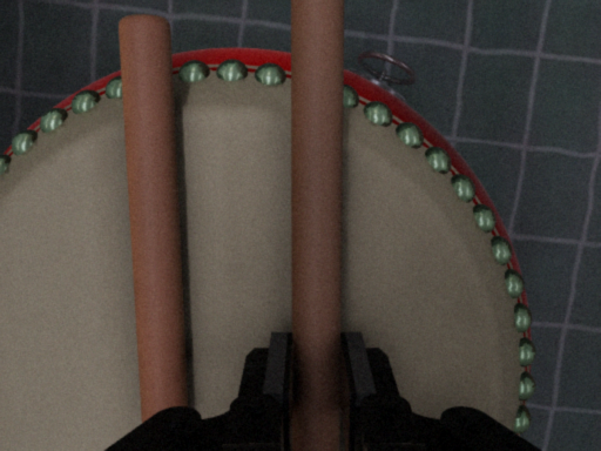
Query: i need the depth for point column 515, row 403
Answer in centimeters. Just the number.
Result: 21.5
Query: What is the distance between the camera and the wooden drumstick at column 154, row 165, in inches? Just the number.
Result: 7.1
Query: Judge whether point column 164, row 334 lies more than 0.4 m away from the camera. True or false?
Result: false
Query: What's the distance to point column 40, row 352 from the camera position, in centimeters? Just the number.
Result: 20.6
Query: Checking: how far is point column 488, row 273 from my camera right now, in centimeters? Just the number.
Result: 20.3
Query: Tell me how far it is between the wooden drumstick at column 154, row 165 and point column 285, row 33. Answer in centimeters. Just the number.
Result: 16.5
